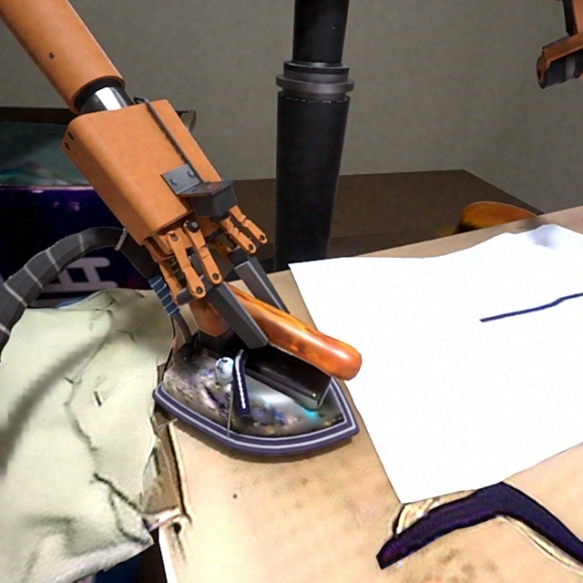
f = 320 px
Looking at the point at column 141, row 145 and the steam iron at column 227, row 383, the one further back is the steam iron at column 227, row 383.
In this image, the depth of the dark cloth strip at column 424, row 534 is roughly 0.279 metres.
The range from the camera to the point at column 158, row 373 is 0.363 metres.
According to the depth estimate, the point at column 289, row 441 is 0.305 metres from the camera.
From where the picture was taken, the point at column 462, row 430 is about 0.352 metres away.
